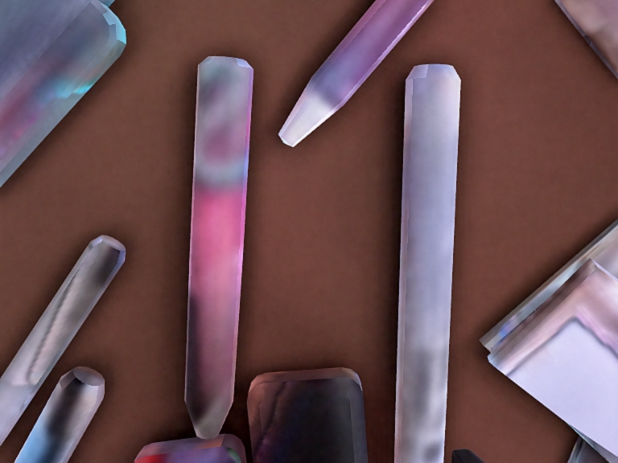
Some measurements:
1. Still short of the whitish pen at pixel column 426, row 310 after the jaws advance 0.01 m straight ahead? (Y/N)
Y
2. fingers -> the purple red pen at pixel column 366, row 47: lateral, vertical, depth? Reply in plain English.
The fingertips will meet the purple red pen at pixel column 366, row 47 after a gripper-frame move of 0.010 m to the right, 0.073 m up and 0.039 m forward.
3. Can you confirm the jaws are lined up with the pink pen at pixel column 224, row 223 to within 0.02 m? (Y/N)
N
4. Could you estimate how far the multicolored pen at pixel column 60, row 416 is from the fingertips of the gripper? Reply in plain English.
Distance from the fingertips to the multicolored pen at pixel column 60, row 416: 0.059 m.
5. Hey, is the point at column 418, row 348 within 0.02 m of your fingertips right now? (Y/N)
N
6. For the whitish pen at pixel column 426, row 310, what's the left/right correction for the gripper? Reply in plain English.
Seen from the wrist camera, the whitish pen at pixel column 426, row 310 is offset from the fingertips by 0.022 m to the right.
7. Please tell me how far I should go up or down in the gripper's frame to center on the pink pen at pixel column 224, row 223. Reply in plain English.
In the gripper's own frame, the vertical correction needed to align with the pink pen at pixel column 224, row 223 is 0.040 m up.
